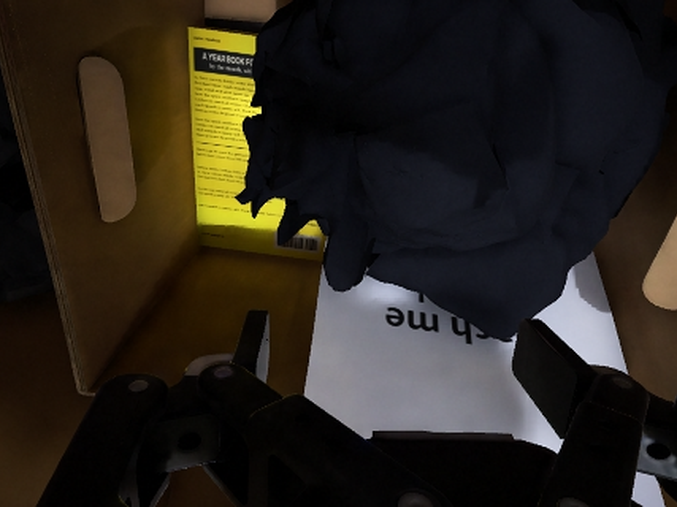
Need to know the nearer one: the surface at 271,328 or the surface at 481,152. the surface at 481,152
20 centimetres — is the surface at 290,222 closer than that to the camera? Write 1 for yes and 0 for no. 0
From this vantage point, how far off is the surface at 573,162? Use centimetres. about 27.4 centimetres
